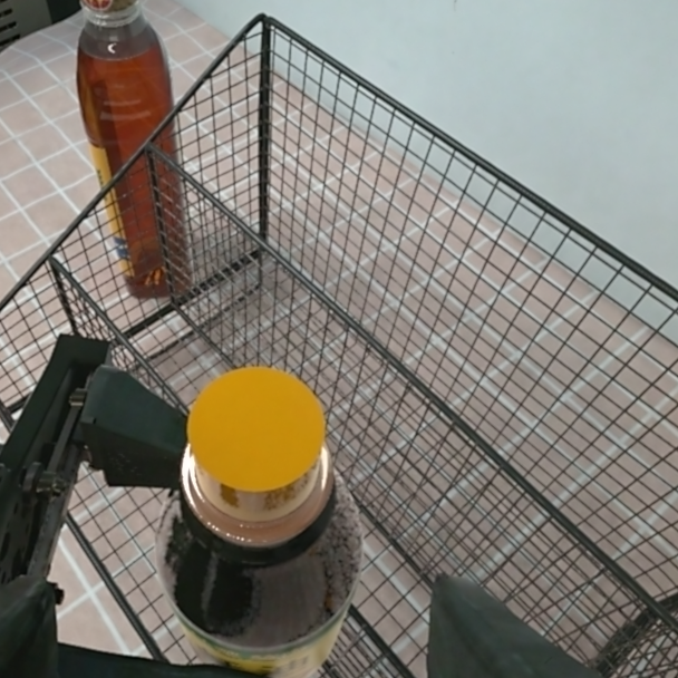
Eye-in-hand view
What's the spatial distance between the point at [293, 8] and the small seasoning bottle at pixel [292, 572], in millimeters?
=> 633 millimeters
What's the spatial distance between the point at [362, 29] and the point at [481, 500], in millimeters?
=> 415 millimeters
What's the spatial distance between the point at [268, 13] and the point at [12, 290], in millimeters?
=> 457 millimeters
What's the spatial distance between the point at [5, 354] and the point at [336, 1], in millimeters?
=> 423 millimeters
